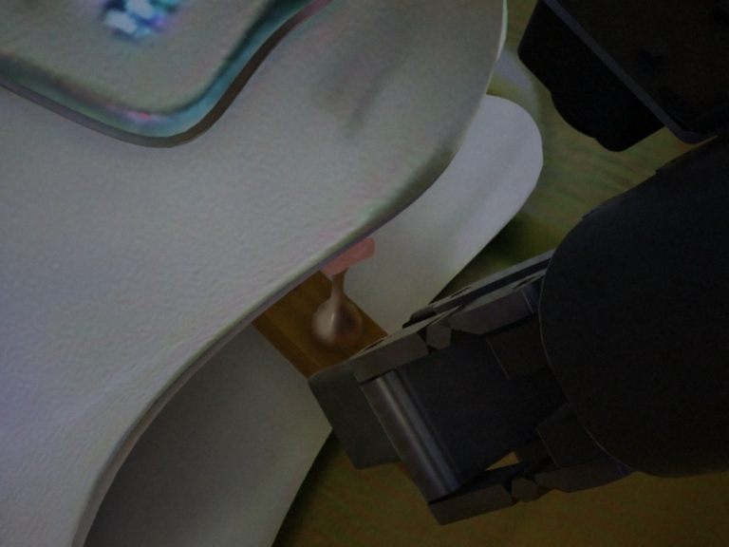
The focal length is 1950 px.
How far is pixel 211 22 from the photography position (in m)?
0.382

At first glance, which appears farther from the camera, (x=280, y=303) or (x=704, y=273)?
(x=280, y=303)

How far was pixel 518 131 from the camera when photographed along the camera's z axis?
1.647ft

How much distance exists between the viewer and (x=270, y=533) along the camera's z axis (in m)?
0.411

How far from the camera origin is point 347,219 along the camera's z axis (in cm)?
36.4

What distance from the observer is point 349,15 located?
39.3cm

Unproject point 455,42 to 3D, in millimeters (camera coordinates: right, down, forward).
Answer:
(19, -47, 399)

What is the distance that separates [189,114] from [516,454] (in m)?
0.093

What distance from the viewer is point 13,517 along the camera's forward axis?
0.352 metres

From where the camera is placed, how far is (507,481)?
1.002 feet

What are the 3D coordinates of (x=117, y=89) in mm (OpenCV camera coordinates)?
(-47, -35, 369)

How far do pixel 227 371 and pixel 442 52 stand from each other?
93 mm

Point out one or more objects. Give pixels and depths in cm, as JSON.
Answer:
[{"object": "nail tip stand", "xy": [329, 328], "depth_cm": 40.6}]

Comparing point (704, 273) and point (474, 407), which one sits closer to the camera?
point (704, 273)

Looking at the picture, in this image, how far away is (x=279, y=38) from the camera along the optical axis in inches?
14.94

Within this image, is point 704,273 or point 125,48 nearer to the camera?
point 704,273

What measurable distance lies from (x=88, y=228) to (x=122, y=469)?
81mm

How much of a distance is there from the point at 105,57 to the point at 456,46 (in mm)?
73
